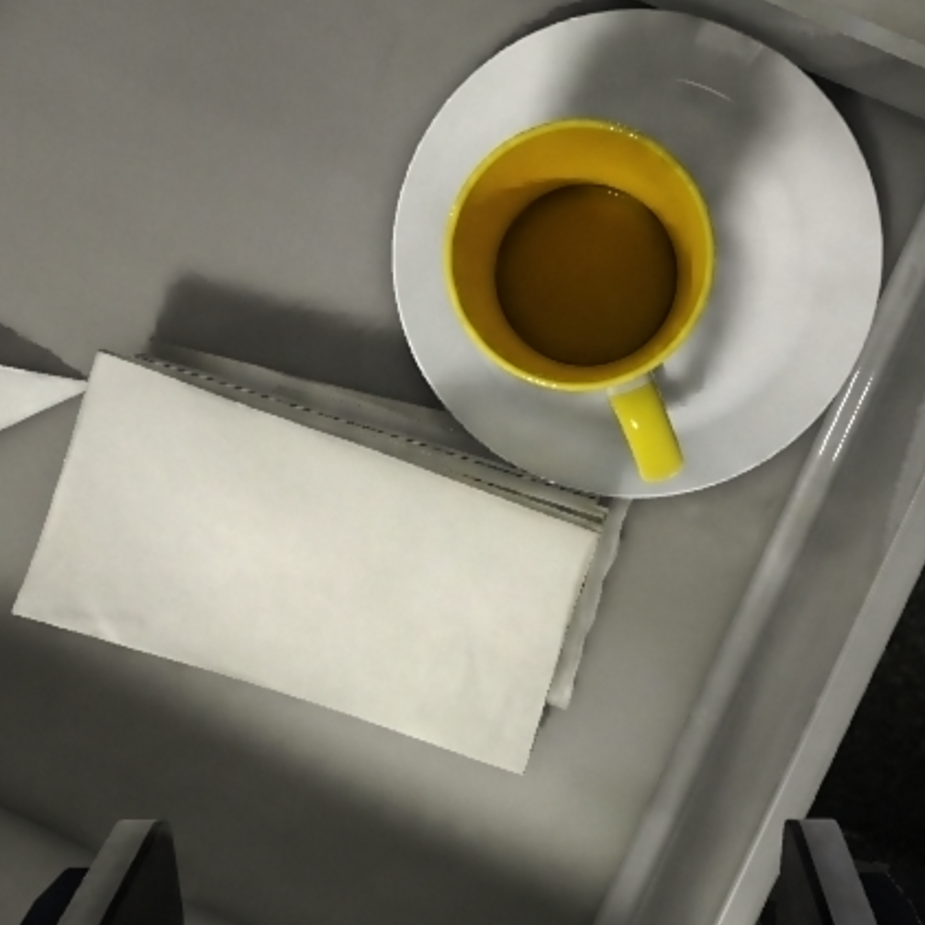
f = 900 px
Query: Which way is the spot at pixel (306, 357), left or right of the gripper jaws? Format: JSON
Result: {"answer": "left"}
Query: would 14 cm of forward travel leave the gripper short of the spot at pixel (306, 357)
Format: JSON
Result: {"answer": true}
